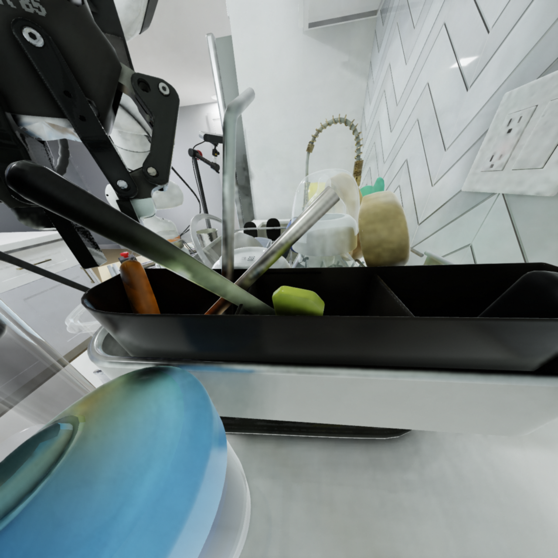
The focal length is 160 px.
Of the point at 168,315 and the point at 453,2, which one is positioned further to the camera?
the point at 453,2

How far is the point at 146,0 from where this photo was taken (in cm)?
20.4

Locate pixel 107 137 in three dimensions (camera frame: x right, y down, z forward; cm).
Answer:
(-9.4, -7.8, 9.0)

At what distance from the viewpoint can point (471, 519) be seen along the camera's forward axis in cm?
11.8

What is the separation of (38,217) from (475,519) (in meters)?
0.34

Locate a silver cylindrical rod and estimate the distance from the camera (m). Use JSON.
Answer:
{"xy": [267, 257], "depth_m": 0.088}

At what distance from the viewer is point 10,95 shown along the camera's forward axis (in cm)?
7.4

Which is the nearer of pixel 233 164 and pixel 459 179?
pixel 233 164

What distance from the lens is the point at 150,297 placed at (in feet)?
0.39

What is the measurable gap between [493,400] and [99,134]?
254 mm

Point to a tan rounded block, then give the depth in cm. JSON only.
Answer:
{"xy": [380, 234], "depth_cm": 10.0}

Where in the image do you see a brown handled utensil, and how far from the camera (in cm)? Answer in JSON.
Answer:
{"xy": [140, 296], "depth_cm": 11.6}

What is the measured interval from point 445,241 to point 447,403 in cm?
37.3

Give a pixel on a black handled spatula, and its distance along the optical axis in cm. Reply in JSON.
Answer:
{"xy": [56, 194], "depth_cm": 5.5}

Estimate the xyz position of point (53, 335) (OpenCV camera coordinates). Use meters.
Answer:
(-1.604, 0.399, 1.159)

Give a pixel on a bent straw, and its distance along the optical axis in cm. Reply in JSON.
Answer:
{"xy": [229, 119], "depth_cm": 10.5}

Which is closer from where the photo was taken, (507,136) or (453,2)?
(507,136)

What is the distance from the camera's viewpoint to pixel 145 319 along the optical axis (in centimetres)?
8.2

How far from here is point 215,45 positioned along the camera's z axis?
793 mm

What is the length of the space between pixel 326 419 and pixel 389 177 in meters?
0.71

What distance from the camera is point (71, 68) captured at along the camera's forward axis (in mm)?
81

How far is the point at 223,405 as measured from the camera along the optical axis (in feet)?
0.37
